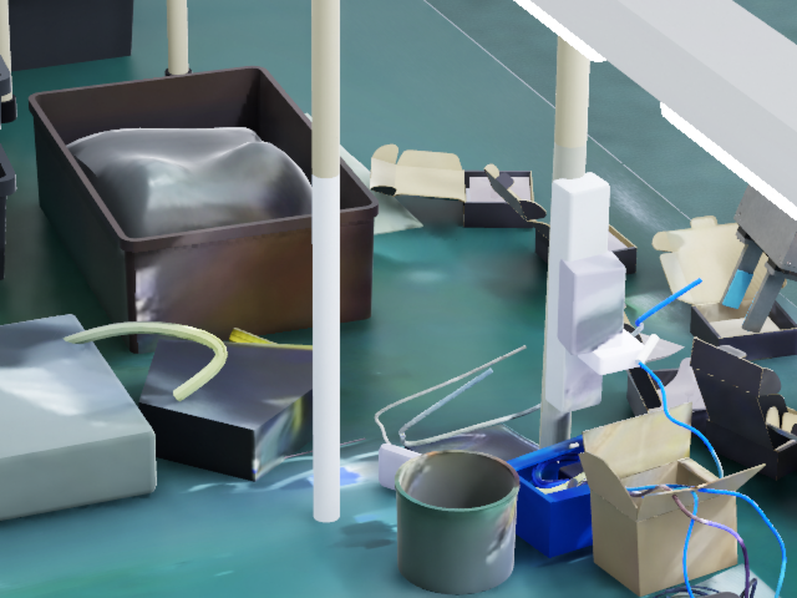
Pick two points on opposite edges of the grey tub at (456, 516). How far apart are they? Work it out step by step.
Real span ~ 12.0 cm
Edges: (397, 522), (515, 522)
Apparent span = 515 - 397 = 118 px
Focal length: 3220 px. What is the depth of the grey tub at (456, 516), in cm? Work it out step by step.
Depth = focal length * real span / apparent span = 3220 * 12.0 / 118 = 327.5 cm
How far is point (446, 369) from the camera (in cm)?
374.2
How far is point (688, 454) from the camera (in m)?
3.366
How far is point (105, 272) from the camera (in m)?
3.833
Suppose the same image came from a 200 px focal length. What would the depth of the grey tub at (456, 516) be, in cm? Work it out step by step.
Depth = focal length * real span / apparent span = 200 * 12.0 / 118 = 20.3 cm
